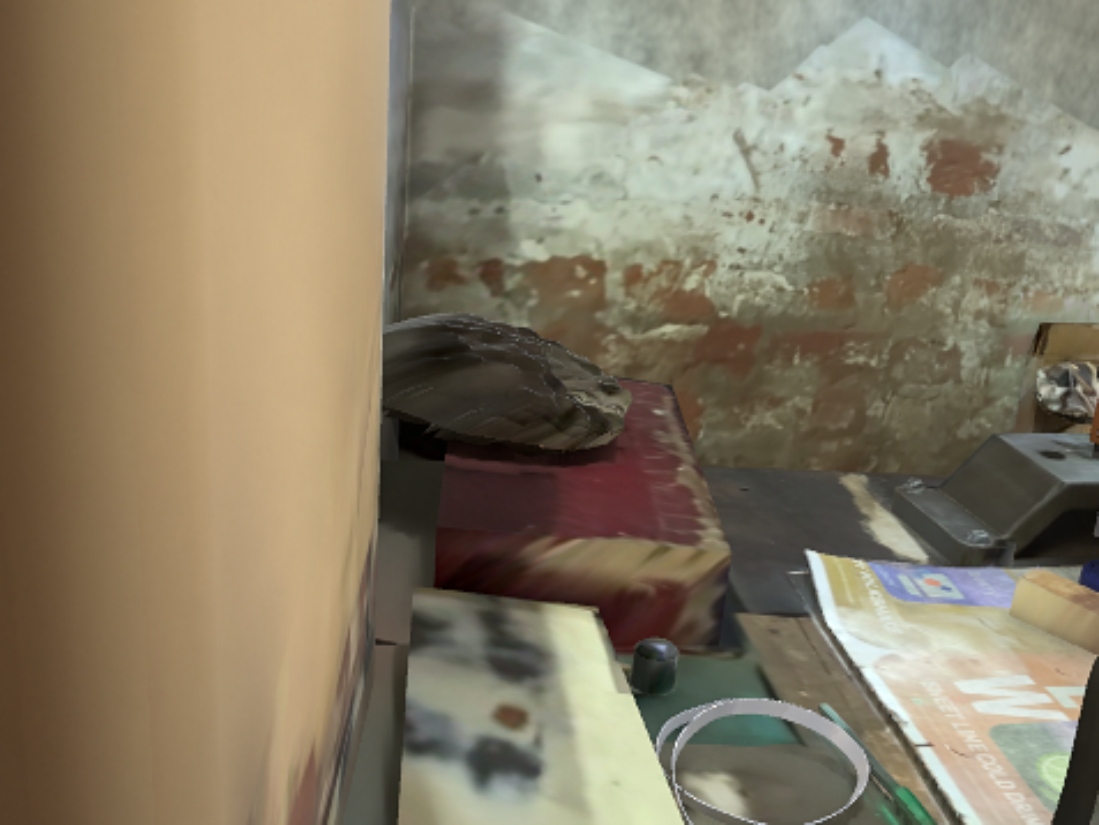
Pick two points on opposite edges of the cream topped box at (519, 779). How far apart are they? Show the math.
Physical span ≈ 15.5 cm
Edge pixels: (401, 773), (668, 787)
Span in pixels = √((668 − 401)² + (787 − 773)²) = 267 px
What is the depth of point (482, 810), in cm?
65.1
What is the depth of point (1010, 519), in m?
1.145
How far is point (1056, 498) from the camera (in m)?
1.134
